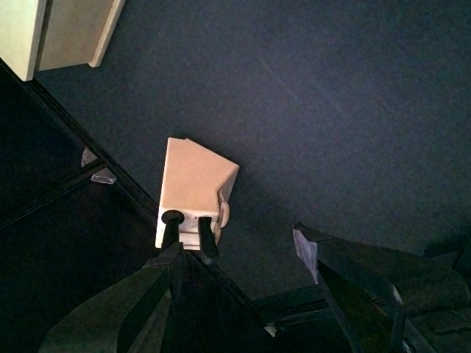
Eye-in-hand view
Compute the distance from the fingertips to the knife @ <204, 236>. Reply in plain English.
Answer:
Looks like 0.118 metres.
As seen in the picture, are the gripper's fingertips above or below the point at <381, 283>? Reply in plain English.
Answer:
The gripper's fingertips appear above the point at <381, 283> in the picture.
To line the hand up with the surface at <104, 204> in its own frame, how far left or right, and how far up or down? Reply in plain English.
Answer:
To line the gripper up with the surface at <104, 204> in its own frame, it should move 0.200 metres to the left and 0.127 metres down.
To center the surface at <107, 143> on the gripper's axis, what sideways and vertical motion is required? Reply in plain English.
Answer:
It's 0.197 metres to the left and 0.031 metres down.
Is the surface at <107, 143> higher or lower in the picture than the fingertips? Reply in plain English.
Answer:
The surface at <107, 143> is higher in the picture.
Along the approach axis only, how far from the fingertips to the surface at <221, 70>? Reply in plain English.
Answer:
0.211 metres from the fingertips.
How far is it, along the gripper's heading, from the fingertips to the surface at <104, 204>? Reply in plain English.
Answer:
The surface at <104, 204>: 0.308 metres.
